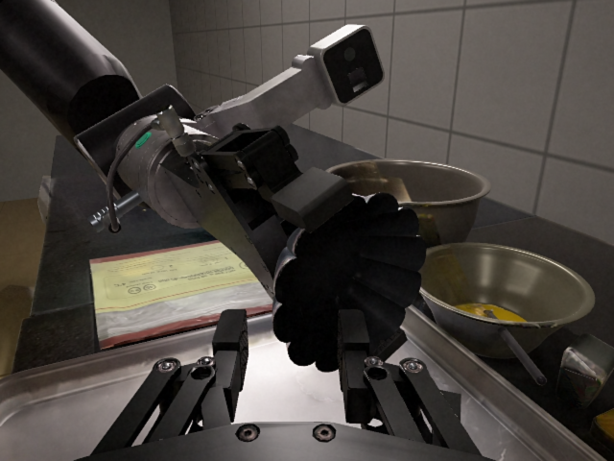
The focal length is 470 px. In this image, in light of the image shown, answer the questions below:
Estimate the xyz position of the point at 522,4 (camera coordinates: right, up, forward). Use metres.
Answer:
(0.365, 0.383, 0.792)

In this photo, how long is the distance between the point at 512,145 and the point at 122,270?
0.698 meters

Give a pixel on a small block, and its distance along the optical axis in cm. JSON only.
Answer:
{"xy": [578, 368], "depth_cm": 38.0}

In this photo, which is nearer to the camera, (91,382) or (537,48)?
(91,382)

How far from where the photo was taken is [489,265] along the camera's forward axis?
543 millimetres

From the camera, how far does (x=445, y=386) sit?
415 millimetres

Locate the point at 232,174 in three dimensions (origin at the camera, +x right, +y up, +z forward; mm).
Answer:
(-26, 19, 162)

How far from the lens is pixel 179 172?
9.26 inches

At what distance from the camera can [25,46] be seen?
1.243 ft

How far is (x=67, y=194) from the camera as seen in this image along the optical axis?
3.126 feet

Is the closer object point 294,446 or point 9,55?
point 294,446

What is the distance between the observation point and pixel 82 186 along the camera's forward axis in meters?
1.003

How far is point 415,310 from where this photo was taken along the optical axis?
48.8 centimetres

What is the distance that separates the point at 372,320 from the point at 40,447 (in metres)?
0.316

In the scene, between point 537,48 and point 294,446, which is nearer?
point 294,446

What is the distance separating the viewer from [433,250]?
0.536m

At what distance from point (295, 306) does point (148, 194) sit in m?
0.130

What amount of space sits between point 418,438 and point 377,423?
29.7 centimetres
